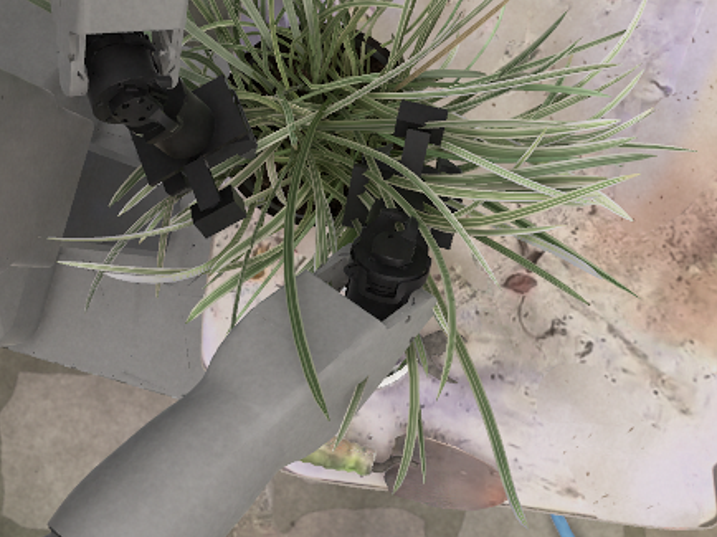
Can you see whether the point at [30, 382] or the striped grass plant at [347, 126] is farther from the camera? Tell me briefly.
The point at [30, 382] is the farther one.

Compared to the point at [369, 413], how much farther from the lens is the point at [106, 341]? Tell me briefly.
Just about 1.6 feet.

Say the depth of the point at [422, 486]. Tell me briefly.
4.4 feet.

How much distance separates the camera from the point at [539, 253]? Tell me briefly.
Somewhere near 4.4 feet.

